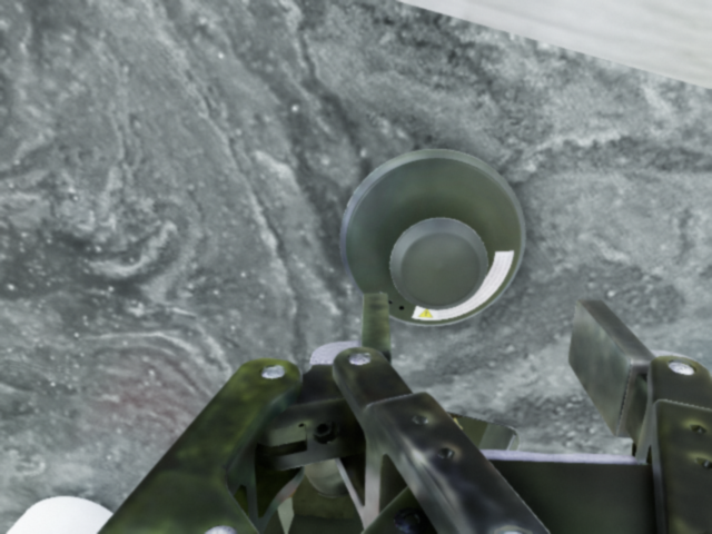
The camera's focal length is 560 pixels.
Prompt: So how far is the point at (167, 297) from the black round lid seen at (445, 266)? I need it in millimetres. Reply in plain English.
Response: In the real scene, the point at (167, 297) and the black round lid seen at (445, 266) are separated by 141mm, point to point.

Prompt: what is distance of the black round lid seen at (445, 266) to the camera
I need it in millimetres. Reply in plain English.
Response: In camera coordinates, the black round lid seen at (445, 266) has a depth of 215mm.

Prompt: Which is closer to the camera if you compare the point at (167, 297) and the point at (547, 33)? Reply in plain English.
Response: Looking at the point at (167, 297) and the point at (547, 33), the camera sits closer to the point at (167, 297).

